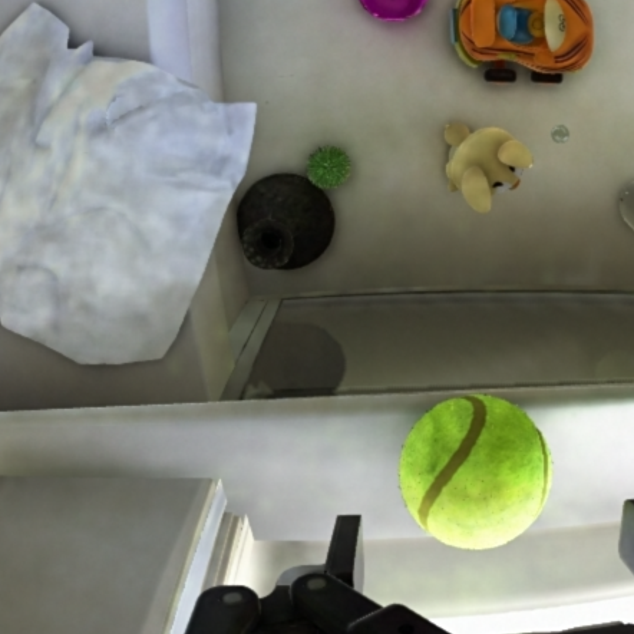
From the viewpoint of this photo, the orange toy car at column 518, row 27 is 35.6 centimeters away.
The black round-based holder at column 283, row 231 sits 40.0 centimeters from the camera.
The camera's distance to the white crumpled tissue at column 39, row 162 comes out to 25.5 centimeters.
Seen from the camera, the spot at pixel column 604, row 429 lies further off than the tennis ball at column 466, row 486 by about 5.2 centimeters.
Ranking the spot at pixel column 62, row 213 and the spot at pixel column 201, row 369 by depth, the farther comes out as the spot at pixel column 201, row 369.
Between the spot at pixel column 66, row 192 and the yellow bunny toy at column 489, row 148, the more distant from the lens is the yellow bunny toy at column 489, row 148.
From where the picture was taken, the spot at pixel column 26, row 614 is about 17.6 centimeters away.
